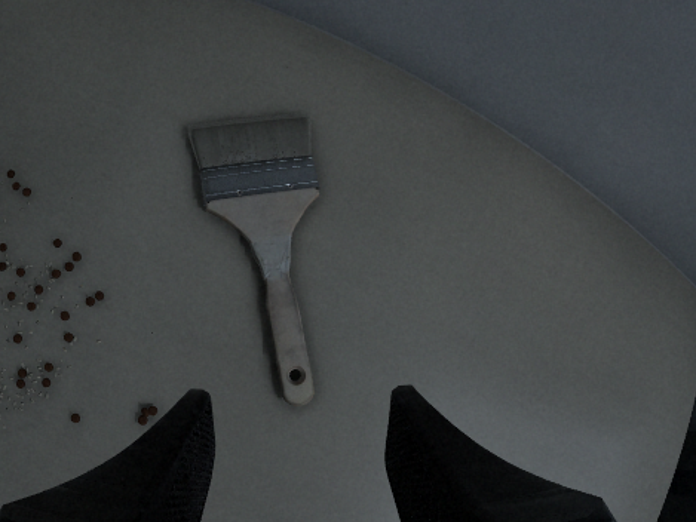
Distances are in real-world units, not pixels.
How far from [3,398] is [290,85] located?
361 millimetres

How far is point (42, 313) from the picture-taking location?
0.290 metres

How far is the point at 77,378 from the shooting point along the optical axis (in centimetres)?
28.8

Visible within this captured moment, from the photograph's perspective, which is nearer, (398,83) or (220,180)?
(220,180)

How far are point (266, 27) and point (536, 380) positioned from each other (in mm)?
419

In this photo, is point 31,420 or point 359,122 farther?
point 359,122

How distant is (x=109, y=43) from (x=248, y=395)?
0.342m

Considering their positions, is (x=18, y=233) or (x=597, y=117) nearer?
(x=18, y=233)

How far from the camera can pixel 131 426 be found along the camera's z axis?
292 mm

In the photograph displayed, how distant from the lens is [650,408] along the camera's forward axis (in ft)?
1.427

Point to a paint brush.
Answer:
[239, 157]

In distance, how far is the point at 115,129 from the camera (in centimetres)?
33.7

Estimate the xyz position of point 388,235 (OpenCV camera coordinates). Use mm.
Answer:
(34, -22, 381)

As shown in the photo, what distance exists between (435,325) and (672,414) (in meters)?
0.366

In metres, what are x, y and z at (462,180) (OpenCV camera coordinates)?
(0.108, -0.075, 0.415)

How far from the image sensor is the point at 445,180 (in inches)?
16.13

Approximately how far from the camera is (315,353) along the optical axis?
0.343 metres

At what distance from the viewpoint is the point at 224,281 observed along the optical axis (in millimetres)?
336
